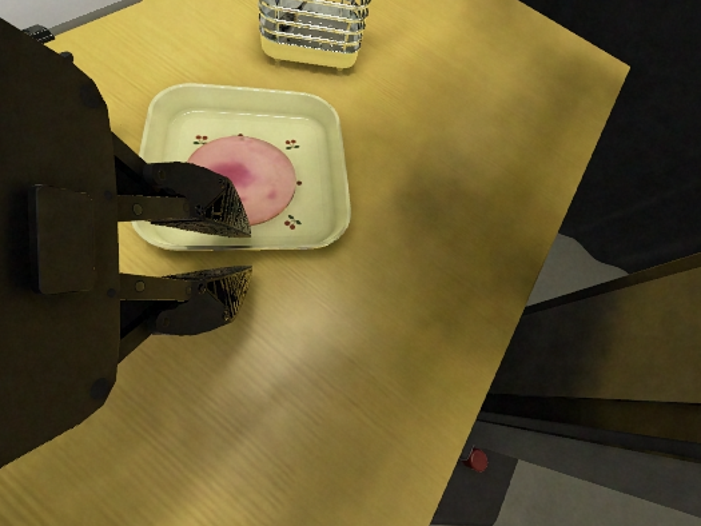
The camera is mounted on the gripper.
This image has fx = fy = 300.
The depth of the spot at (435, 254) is 25.7 centimetres.
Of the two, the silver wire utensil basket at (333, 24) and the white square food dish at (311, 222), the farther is the silver wire utensil basket.
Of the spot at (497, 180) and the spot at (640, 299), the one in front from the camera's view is the spot at (640, 299).
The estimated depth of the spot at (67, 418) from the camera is 5.9 centimetres.
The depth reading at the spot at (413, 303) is 23.6 centimetres.
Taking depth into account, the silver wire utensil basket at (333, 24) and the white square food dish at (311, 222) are 24.6 centimetres apart.
